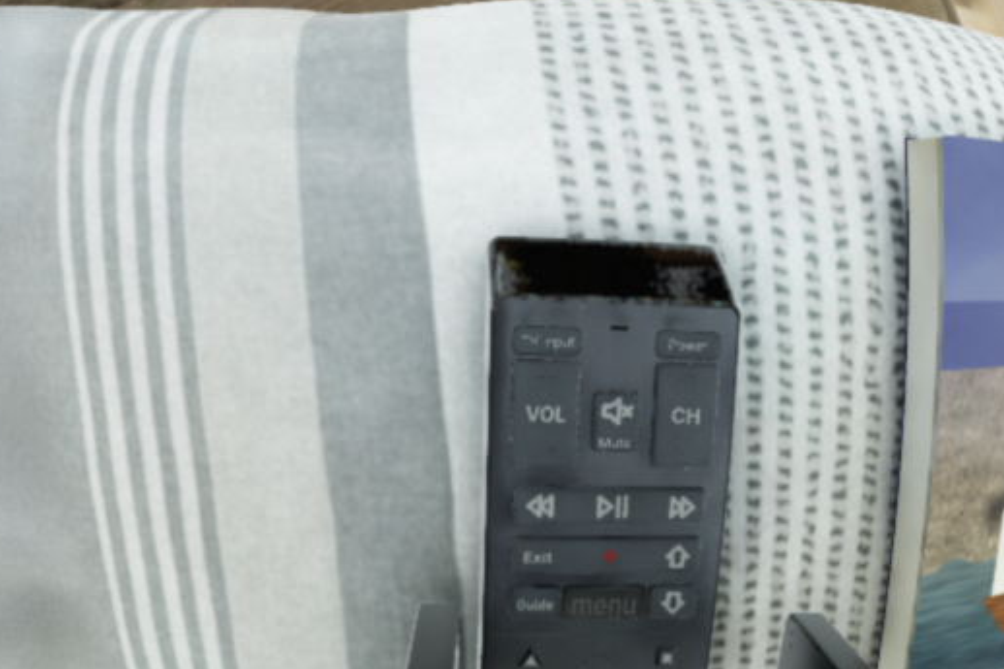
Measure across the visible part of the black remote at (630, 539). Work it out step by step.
Physical span ≈ 4.4 cm
Endpoints: (480, 536), (722, 542)
Span in pixels = √((722 - 480)² + (542 - 536)²) = 242 px
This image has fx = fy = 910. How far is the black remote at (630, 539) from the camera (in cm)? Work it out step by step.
Distance from the camera = focal length · physical span / span in pixels = 910 · 4.4 / 242 = 16.5 cm
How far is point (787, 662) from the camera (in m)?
0.155
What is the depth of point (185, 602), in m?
0.185
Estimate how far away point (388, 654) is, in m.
0.181
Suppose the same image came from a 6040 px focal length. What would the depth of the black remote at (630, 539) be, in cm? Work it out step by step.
Distance from the camera = focal length · physical span / span in pixels = 6040 · 4.4 / 242 = 109.8 cm
